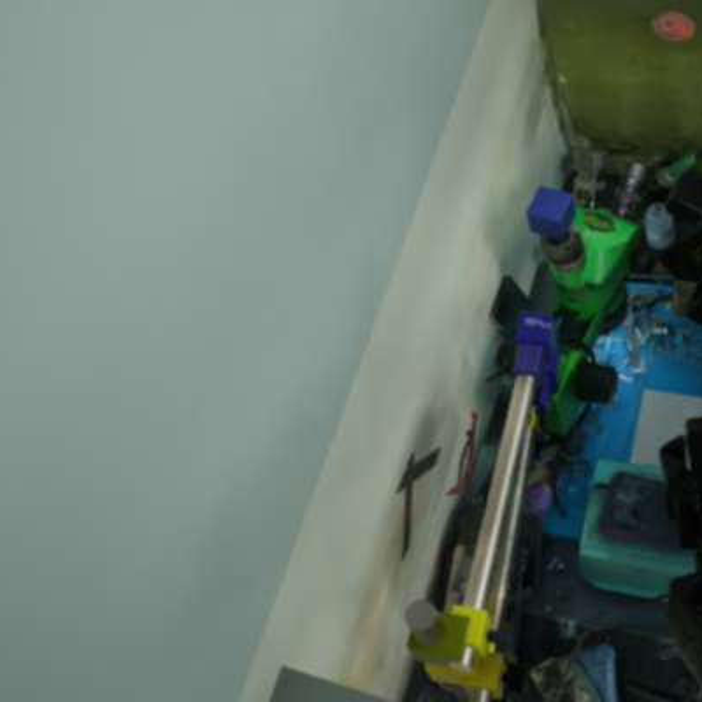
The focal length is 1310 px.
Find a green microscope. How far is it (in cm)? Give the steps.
Position in the image: (574, 225)
Edge pixels: (453, 692), (600, 207)
Apparent size = √((600 − 453)² + (692 − 207)²) = 507 px
Actual size ≈ 61.2 cm
Distance from the camera = focal length × actual size / apparent size = 1310 × 61.2 / 507 = 158.1 cm
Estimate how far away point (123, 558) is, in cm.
96.3
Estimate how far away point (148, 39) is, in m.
0.883
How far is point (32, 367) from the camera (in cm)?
82.3
